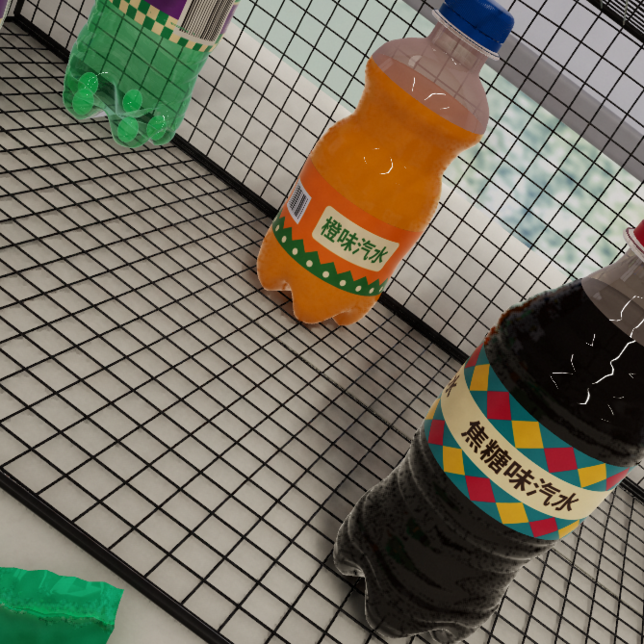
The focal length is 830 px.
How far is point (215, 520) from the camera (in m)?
0.26
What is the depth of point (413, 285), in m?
0.51
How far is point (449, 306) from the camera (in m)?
0.51
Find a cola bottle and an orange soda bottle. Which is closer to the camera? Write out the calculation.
Cola bottle: pixel (540, 420), depth ≈ 21.5 cm
Orange soda bottle: pixel (427, 91), depth ≈ 32.6 cm
Depths: 21.5 < 32.6
Closer: cola bottle
